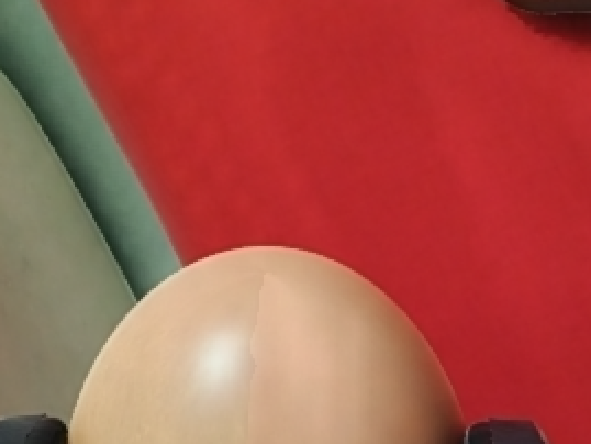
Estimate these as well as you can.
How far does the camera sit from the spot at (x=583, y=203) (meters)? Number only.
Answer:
0.253
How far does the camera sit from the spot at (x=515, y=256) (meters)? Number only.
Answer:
0.257
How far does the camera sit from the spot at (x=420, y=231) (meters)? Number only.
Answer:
0.255
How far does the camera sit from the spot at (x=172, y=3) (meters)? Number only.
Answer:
0.245
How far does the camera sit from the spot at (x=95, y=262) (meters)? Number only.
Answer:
0.290
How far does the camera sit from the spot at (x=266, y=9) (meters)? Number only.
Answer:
0.245
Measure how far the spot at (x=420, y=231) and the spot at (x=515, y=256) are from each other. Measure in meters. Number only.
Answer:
0.017
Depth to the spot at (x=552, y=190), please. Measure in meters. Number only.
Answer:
0.253
